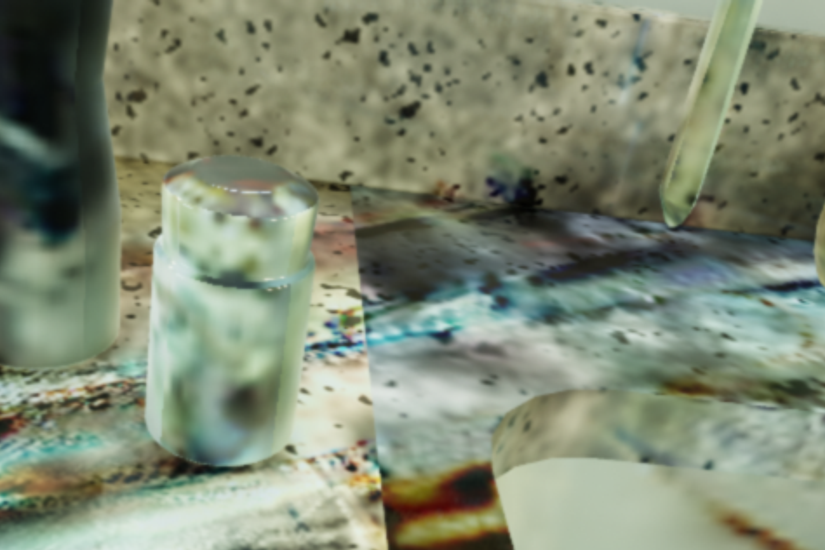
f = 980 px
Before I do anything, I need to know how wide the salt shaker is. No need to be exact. about 4 cm
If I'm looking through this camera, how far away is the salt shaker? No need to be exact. about 25 cm
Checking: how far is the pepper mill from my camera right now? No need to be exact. about 30 cm
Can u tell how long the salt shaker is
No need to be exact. about 9 cm
